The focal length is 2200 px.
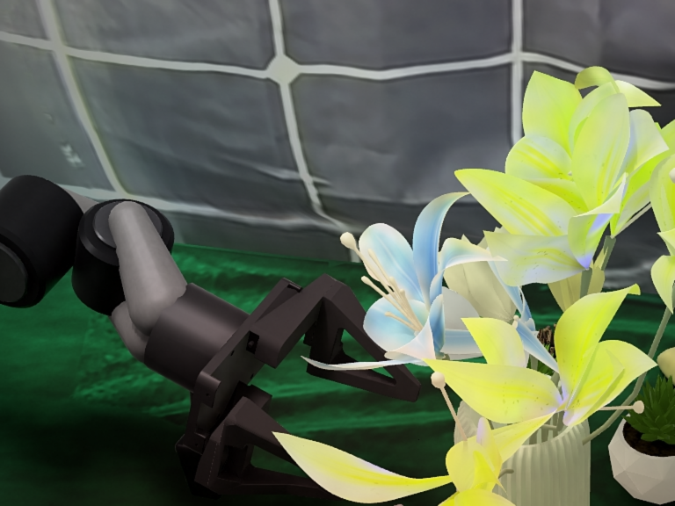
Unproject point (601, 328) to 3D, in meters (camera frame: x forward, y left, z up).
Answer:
(1.089, -0.131, -0.038)

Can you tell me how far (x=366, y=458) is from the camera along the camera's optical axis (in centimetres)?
143.4

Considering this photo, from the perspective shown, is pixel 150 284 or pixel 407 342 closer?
pixel 407 342

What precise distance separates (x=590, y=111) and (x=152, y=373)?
17.63 inches

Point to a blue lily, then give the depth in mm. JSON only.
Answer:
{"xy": [386, 251], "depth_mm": 1200}

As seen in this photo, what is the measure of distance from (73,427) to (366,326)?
0.357m

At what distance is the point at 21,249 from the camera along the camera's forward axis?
50.94 inches

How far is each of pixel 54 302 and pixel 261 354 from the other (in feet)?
1.147

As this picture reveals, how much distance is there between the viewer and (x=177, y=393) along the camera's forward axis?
1.498 m

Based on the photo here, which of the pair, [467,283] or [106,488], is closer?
[467,283]

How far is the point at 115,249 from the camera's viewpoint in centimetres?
130.6

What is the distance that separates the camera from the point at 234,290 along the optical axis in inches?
62.33

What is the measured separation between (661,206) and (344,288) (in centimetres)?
26.0

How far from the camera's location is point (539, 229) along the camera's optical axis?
3.812 feet

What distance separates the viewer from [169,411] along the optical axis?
1484 millimetres

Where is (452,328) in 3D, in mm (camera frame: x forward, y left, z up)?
(1215, -63, -42)

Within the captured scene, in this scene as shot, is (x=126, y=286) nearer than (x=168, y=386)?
Yes

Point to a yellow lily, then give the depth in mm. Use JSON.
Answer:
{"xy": [325, 468], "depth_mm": 1091}

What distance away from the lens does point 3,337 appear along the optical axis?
5.116 ft
